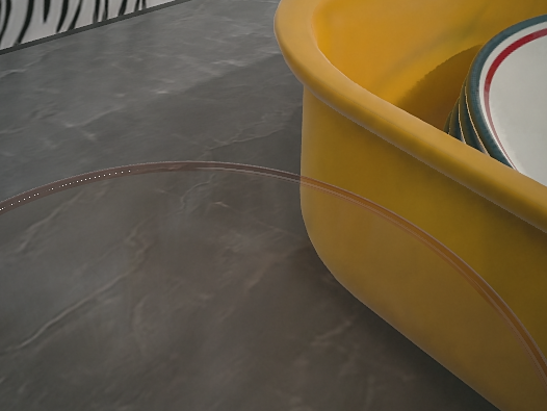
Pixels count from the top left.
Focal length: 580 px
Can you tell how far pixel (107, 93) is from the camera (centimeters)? approx. 24.7 centimeters
